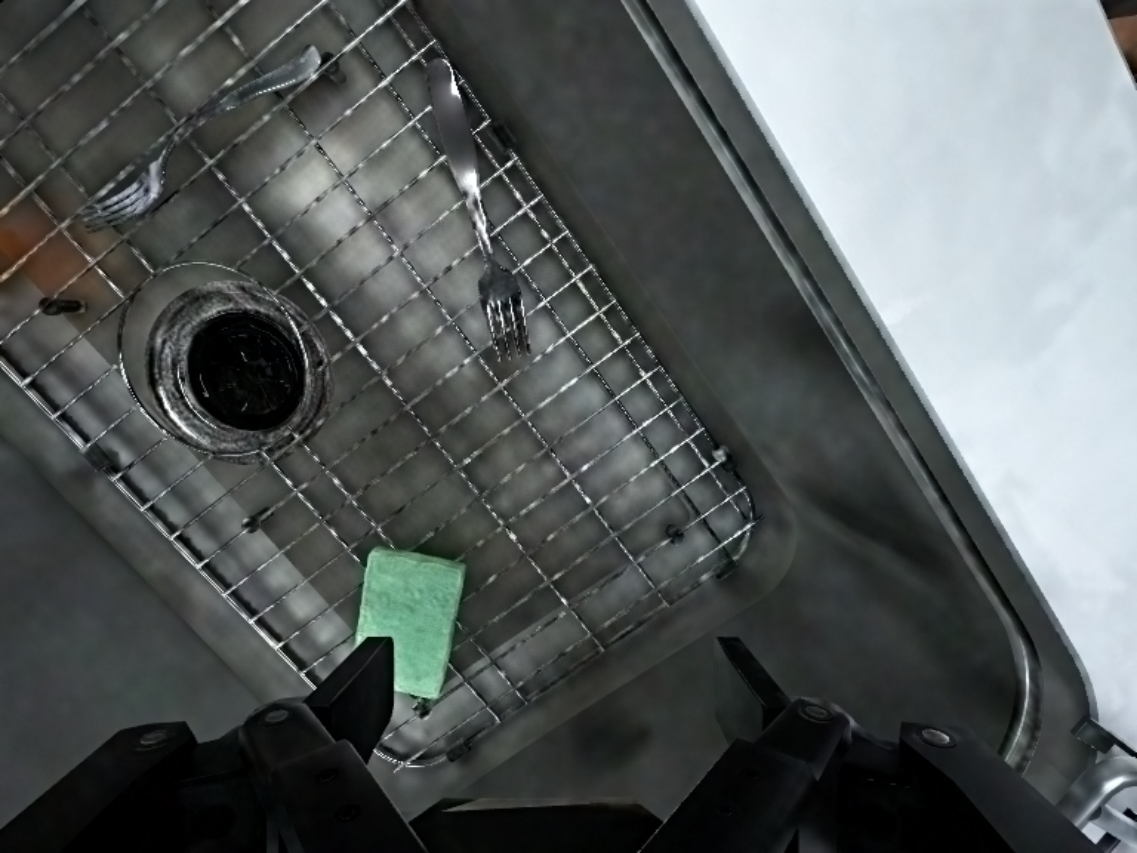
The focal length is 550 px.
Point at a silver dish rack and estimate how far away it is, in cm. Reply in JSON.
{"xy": [1072, 803], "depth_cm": 16.4}
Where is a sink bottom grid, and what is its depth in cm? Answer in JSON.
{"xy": [495, 131], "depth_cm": 33.8}
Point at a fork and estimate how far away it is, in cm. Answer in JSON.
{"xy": [450, 110], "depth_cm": 33.4}
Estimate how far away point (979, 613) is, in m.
0.220
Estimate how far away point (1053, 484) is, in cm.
16.8
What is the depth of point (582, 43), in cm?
20.0
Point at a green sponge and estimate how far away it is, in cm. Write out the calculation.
Position in the image: (403, 609)
Edge pixels: (360, 613), (454, 631)
Span in pixels = sqrt((454 - 360)^2 + (631 - 613)^2) = 96 px
Physical span: about 6.8 cm
Distance = focal length * physical span / span in pixels = 550 * 6.8 / 96 = 39.0 cm
